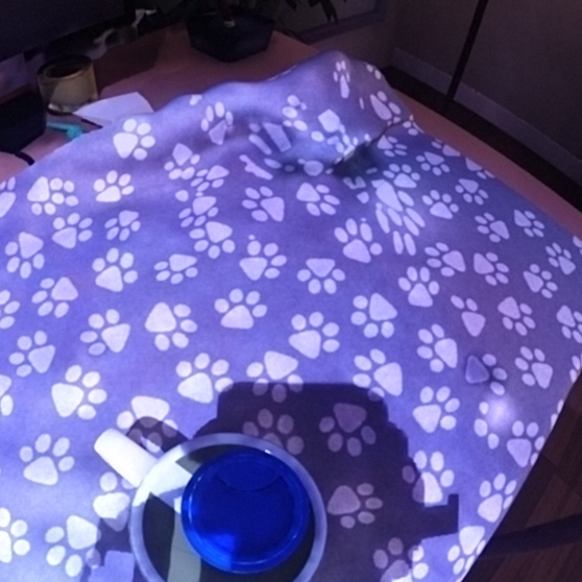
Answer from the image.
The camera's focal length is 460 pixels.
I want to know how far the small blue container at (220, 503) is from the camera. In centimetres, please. Maybe 12.2 cm.
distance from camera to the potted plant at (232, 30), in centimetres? Roughly 50.8 cm from the viewpoint.
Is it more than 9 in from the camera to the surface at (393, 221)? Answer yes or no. yes
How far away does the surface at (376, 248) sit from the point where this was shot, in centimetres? Around 36.1 cm.
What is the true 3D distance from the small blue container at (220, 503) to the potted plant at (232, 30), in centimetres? They're about 54.8 cm apart.
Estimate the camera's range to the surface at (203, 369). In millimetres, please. Close to 285 mm.
